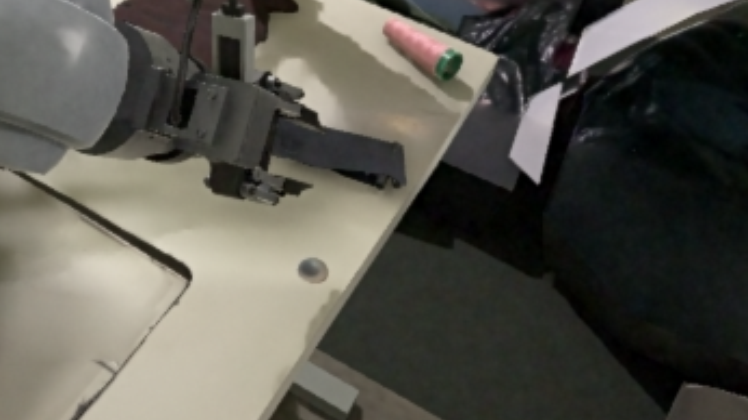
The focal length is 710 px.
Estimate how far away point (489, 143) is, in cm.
159.9
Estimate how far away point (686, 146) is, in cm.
159.5
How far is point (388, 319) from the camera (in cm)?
147.5
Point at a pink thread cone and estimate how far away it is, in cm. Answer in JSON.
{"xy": [433, 55], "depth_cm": 82.3}
